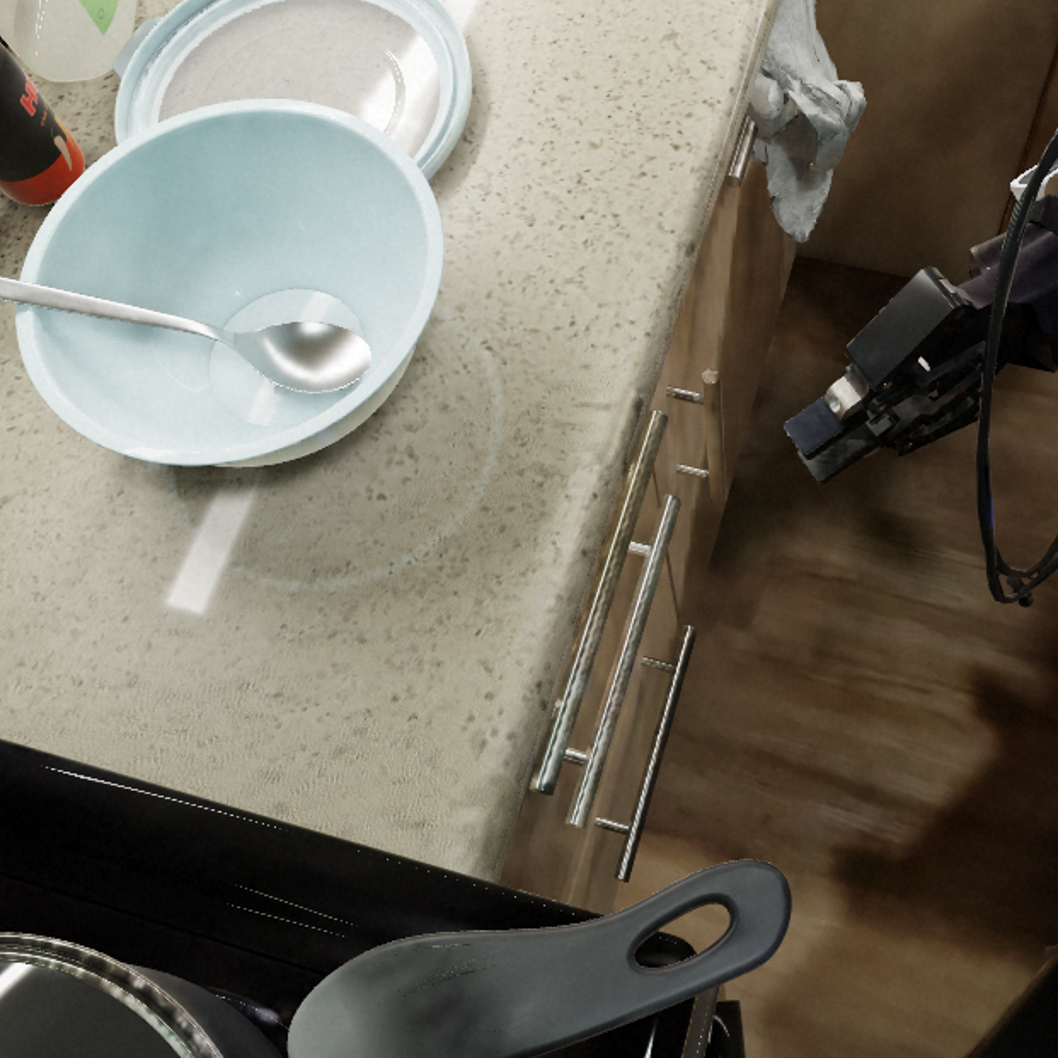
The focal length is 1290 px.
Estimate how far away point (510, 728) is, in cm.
54.3
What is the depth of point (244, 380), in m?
0.621
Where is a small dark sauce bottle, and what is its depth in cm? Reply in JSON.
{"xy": [0, 115], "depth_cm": 61.5}
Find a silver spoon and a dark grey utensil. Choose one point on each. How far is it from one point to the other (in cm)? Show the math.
Silver spoon: pixel (316, 368), depth ≈ 61.7 cm
Dark grey utensil: pixel (447, 985), depth ≈ 35.3 cm
Gap in the image plane ≈ 20.6 cm
Depth gap = 61.7 - 35.3 = 26.4 cm
Straight-line distance = √(gap in the image plane² + depth gap²) = √(20.6² + 26.4²) = 33.5 cm
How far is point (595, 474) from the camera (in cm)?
59.3
